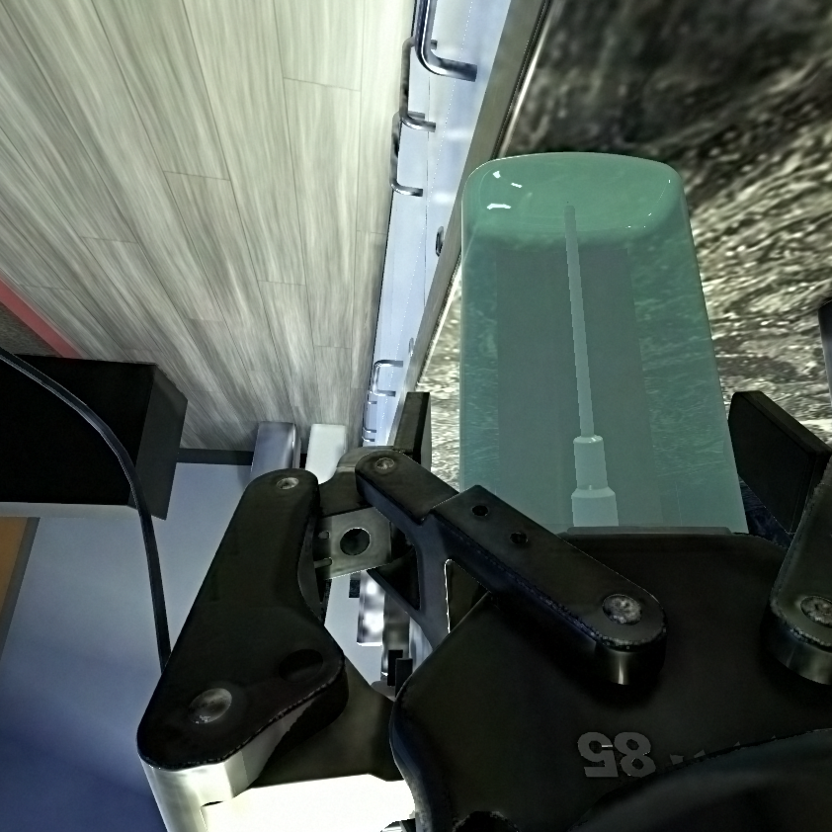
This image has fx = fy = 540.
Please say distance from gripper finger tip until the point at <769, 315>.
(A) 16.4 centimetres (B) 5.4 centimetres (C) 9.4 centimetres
(A)

